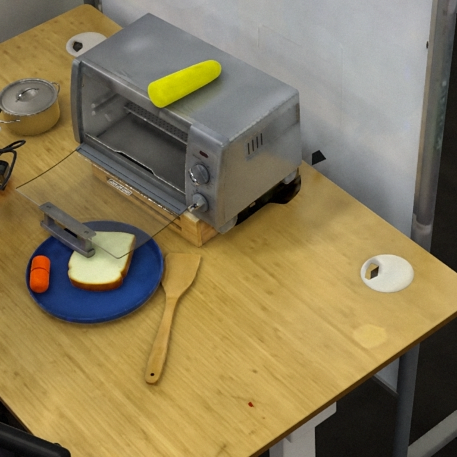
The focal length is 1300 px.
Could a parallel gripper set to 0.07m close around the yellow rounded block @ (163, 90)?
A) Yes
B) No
A
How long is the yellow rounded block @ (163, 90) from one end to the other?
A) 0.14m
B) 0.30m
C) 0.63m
A
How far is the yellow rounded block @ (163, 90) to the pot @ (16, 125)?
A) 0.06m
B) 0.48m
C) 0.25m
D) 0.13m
B
